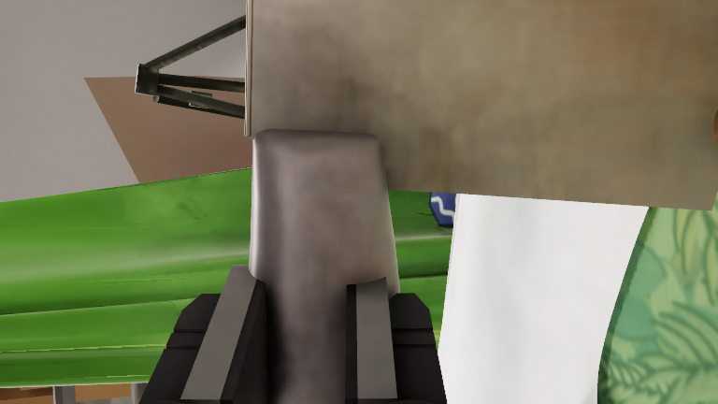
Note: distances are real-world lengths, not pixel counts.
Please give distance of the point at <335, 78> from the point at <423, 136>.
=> 1.8 centimetres
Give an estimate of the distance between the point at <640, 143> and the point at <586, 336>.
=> 18.1 centimetres
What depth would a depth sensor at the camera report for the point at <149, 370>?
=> 132.5 centimetres
